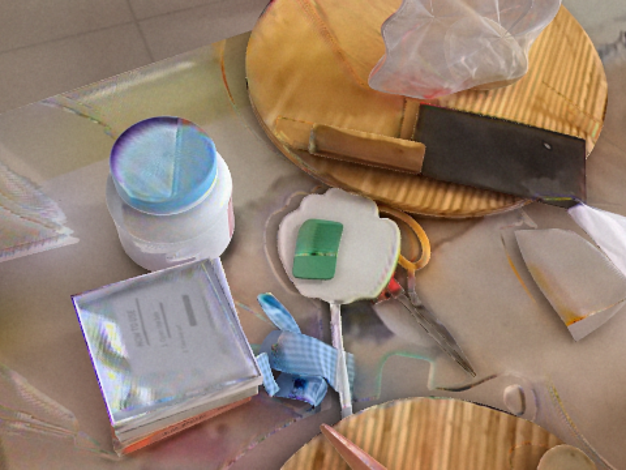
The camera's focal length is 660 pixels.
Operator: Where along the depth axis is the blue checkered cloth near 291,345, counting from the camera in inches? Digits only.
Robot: 23.4
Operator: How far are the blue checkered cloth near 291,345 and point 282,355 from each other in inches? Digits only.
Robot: 0.5
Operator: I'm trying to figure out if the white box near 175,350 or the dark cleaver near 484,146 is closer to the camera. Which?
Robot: white box
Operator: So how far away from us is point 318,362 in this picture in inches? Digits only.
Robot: 23.5
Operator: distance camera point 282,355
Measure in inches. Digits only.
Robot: 23.2
